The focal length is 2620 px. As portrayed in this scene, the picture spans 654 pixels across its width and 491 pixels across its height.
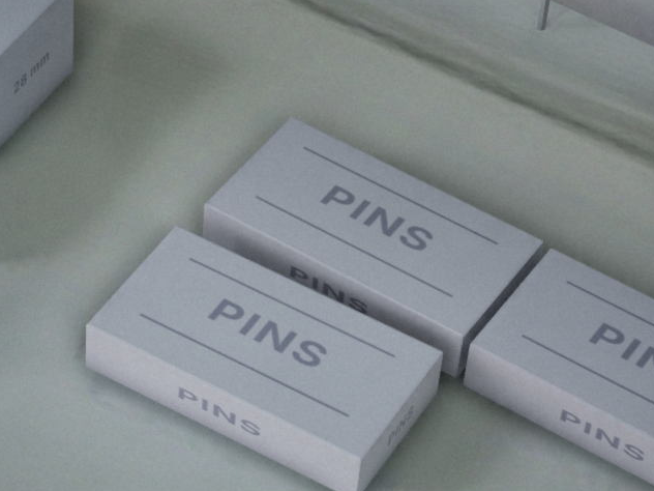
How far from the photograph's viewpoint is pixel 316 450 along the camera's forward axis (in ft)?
1.782

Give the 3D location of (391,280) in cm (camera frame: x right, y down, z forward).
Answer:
(1.4, 0.8, 57.4)

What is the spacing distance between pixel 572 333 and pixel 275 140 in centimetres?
8.6

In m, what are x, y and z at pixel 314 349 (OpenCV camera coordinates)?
(-0.003, 0.022, 0.558)

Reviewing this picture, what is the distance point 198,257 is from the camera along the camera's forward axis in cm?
57.4

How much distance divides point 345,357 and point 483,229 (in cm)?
5.1

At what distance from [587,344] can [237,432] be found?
78 millimetres

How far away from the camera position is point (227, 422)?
0.553 metres

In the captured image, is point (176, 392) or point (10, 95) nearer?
point (176, 392)

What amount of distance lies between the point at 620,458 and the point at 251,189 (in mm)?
104

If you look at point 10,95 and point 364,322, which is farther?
point 10,95

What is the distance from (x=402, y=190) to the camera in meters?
0.594

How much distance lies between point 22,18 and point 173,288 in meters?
0.080

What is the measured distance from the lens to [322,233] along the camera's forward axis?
58.2cm

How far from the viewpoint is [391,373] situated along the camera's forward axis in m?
0.555

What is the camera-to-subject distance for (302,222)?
1.917 feet

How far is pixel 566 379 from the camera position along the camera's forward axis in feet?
1.829

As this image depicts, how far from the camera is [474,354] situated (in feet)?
1.849

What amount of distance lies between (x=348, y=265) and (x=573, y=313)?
0.051 metres

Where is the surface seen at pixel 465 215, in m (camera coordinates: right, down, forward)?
(0.031, -0.007, 0.590)

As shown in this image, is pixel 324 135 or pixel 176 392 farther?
pixel 324 135
